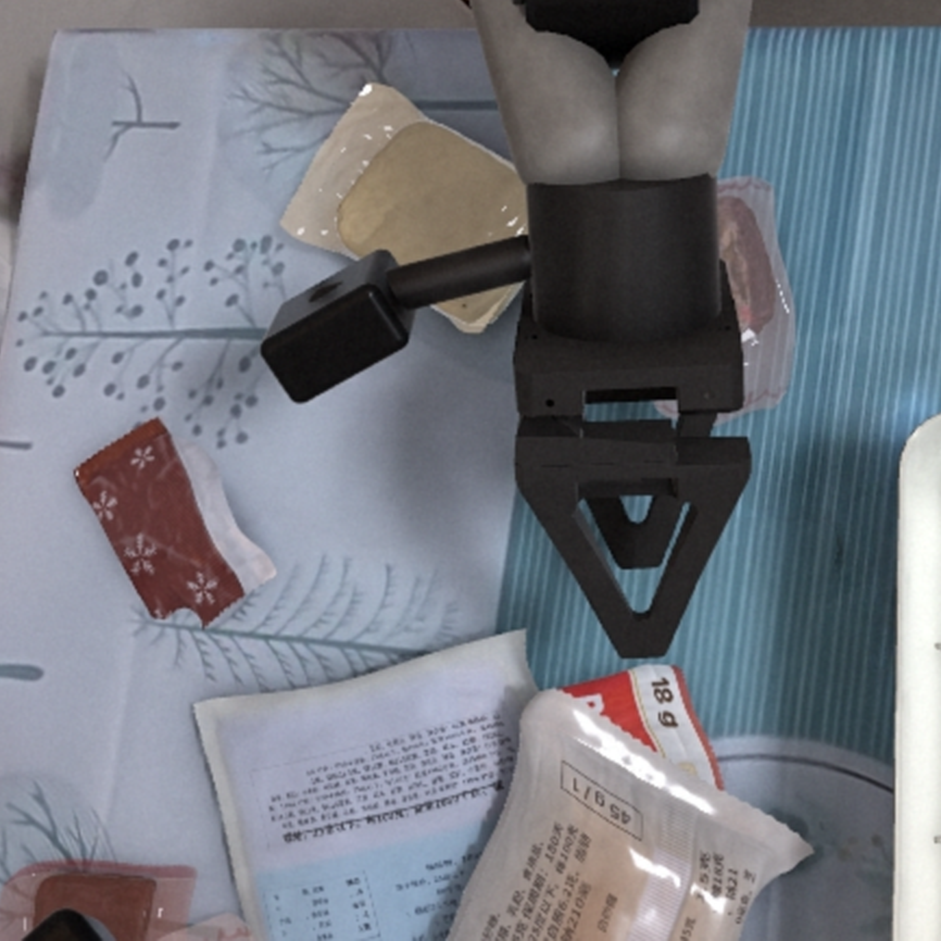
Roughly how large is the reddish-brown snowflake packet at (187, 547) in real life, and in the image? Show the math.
Physical size ≈ 8.4 cm
Edge pixels: (124, 434), (223, 611)
Size in pixels = √((223 − 124)² + (611 − 434)²) = 203 px
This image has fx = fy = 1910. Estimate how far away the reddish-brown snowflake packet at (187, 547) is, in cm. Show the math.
Distance = focal length × physical size / size in pixels = 1910 × 8.4 / 203 = 79.0 cm
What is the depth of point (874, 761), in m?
0.659
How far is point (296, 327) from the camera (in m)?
0.564
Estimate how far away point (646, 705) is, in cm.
68.0
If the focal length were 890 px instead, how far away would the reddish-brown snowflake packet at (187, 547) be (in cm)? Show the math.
Distance = focal length × physical size / size in pixels = 890 × 8.4 / 203 = 36.8 cm
